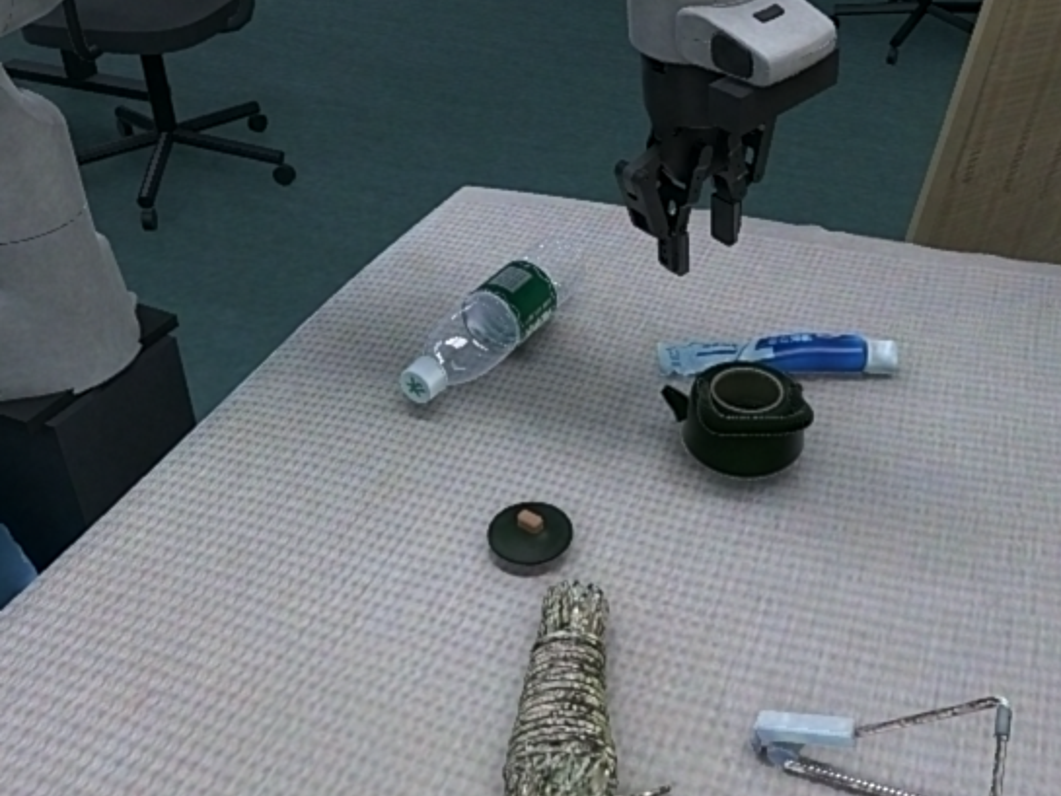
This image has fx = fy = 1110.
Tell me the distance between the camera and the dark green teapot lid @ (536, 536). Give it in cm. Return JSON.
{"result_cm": 77.7}
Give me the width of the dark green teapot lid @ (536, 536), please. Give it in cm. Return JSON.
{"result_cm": 6.2}
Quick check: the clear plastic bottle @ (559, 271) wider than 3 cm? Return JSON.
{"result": true}
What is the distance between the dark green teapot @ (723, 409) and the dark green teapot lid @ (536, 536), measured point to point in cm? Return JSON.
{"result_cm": 17.2}
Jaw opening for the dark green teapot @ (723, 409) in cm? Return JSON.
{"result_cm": 10.0}
